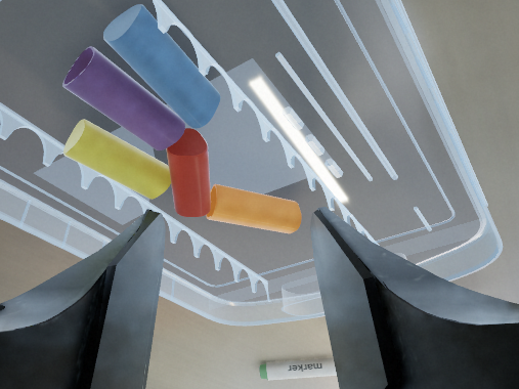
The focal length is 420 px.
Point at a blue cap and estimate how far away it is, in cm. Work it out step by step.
Location: (193, 92)
Opposite edges: (117, 16), (213, 114)
Size in the image = sqrt((213 - 117)^2 + (114 - 16)^2) = 137 px
True size: about 3.4 cm
Depth = focal length * true size / size in the image = 420 * 3.4 / 137 = 10.4 cm
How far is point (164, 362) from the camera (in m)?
0.335
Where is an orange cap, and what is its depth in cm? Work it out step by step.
Location: (243, 208)
Opposite edges: (251, 227), (258, 193)
Size in the image = sqrt((258 - 251)^2 + (227 - 193)^2) = 35 px
True size: about 1.2 cm
Depth = focal length * true size / size in the image = 420 * 1.2 / 35 = 14.4 cm
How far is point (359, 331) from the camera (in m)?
0.094
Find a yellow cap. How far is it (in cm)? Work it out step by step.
Location: (93, 148)
Opposite edges: (70, 135), (169, 185)
Size in the image = sqrt((169 - 70)^2 + (185 - 135)^2) = 111 px
True size: about 3.4 cm
Depth = focal length * true size / size in the image = 420 * 3.4 / 111 = 12.9 cm
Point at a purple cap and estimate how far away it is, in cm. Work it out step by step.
Location: (92, 89)
Opposite edges: (73, 64), (181, 137)
Size in the image = sqrt((181 - 73)^2 + (137 - 64)^2) = 130 px
True size: about 3.4 cm
Depth = focal length * true size / size in the image = 420 * 3.4 / 130 = 11.0 cm
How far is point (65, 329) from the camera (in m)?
0.074
